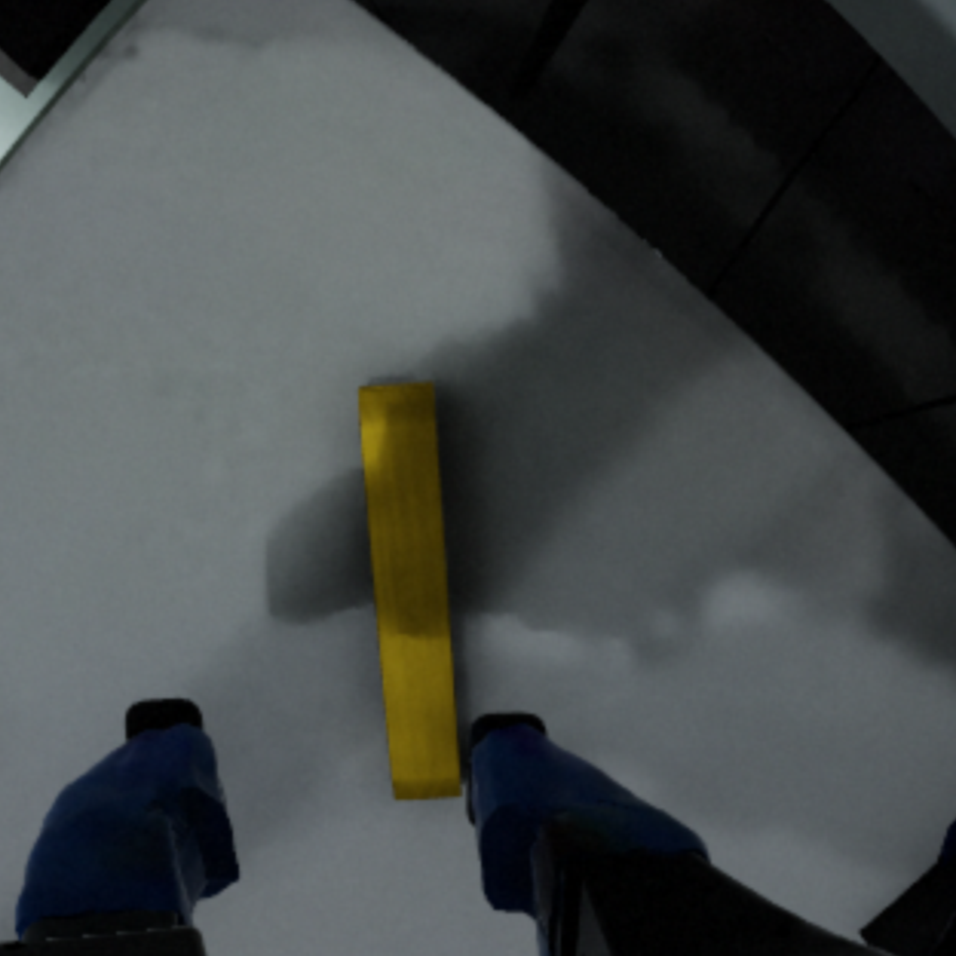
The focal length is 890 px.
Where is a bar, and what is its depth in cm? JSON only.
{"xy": [402, 531], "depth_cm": 15.0}
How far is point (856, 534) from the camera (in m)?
0.157
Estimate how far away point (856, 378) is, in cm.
88.6
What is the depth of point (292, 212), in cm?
15.5
